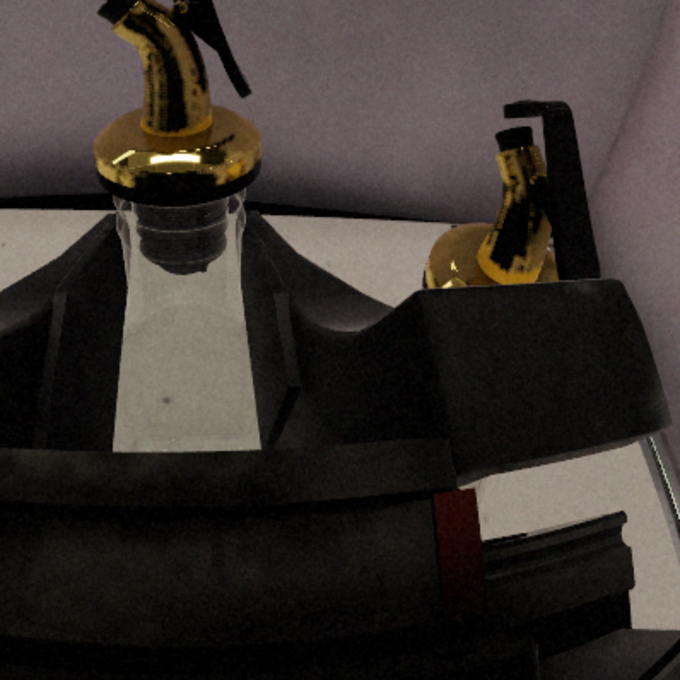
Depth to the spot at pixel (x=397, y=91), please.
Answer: Depth: 479 millimeters.
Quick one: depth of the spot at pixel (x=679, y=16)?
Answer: It's about 411 millimeters away.
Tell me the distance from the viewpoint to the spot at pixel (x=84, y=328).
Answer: Estimated at 91 millimeters.
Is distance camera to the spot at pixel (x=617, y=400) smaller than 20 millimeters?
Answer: no
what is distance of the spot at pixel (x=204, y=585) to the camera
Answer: I'd say 28 millimeters.
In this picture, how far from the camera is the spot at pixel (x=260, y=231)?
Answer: About 123 millimeters from the camera.
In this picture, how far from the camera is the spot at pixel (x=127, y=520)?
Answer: Close to 28 millimeters.
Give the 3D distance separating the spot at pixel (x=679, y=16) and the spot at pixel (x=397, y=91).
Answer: Roughly 303 millimeters in a straight line.
